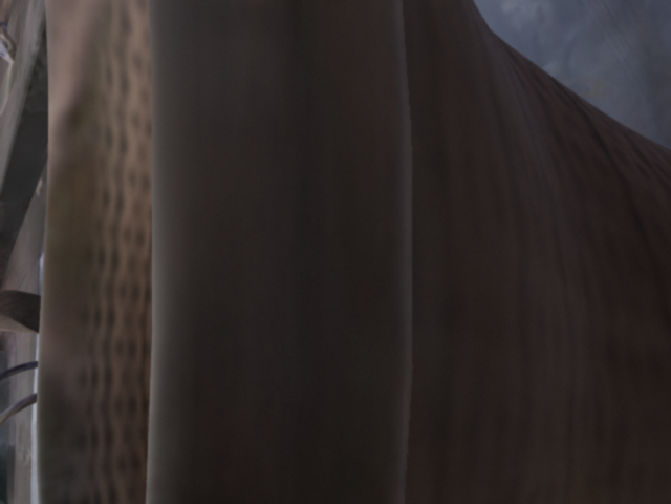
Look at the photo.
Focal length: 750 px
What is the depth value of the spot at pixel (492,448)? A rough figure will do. 14 cm from the camera.
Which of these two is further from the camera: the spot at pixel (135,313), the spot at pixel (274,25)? The spot at pixel (135,313), by depth.
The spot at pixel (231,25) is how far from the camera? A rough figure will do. Somewhere near 8 cm.
